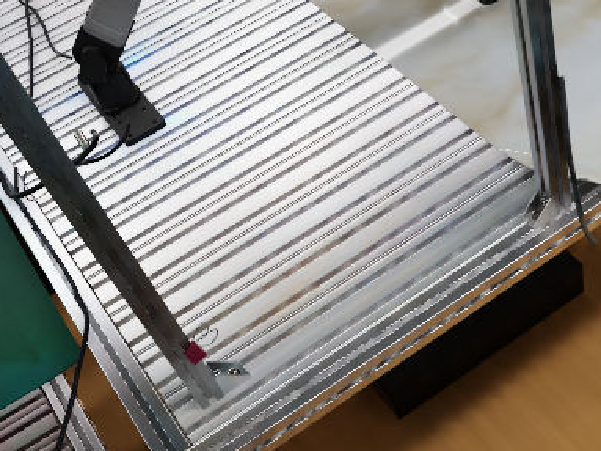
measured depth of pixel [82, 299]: 1.22 m
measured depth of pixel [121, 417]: 2.03 m
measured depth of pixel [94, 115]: 1.49 m
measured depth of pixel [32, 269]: 1.35 m
